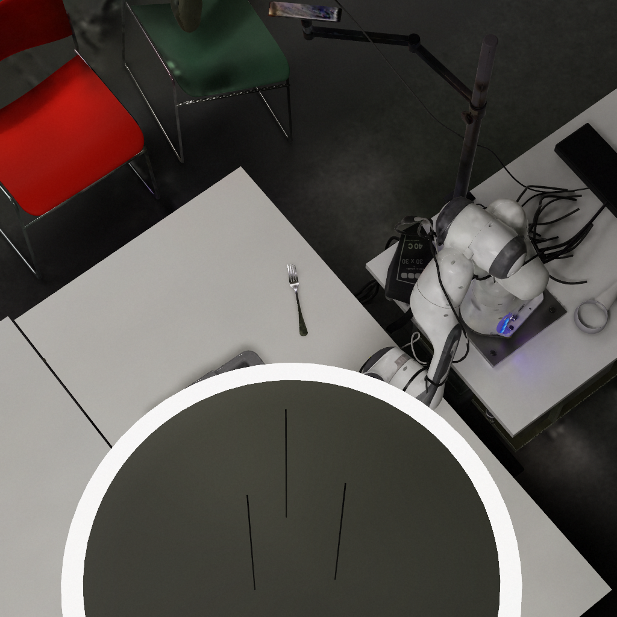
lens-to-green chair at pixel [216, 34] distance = 15.9 feet
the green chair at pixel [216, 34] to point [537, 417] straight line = 5.3 feet
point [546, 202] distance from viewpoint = 14.1 feet
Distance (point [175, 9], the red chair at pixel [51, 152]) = 1.8 feet
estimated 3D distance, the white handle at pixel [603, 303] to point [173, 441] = 7.3 feet
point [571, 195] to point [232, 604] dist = 8.2 feet
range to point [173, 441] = 7.1 feet
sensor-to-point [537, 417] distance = 13.3 feet
